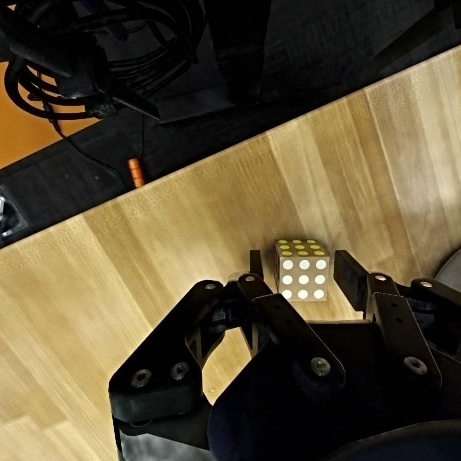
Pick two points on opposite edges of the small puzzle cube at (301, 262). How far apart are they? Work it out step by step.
Real span ≈ 4.0 cm
Endpoints: (301, 239), (301, 301)
Apparent span = 301 - 239 = 62 px
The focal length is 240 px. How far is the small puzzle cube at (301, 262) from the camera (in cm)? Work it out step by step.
Distance = focal length · real span / apparent span = 240 · 4.0 / 62 = 15.5 cm
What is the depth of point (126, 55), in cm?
79.6
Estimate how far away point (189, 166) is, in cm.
15.7
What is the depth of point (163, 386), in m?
0.062
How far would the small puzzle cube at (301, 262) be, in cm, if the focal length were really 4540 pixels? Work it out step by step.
Distance = focal length · real span / apparent span = 4540 · 4.0 / 62 = 292.9 cm
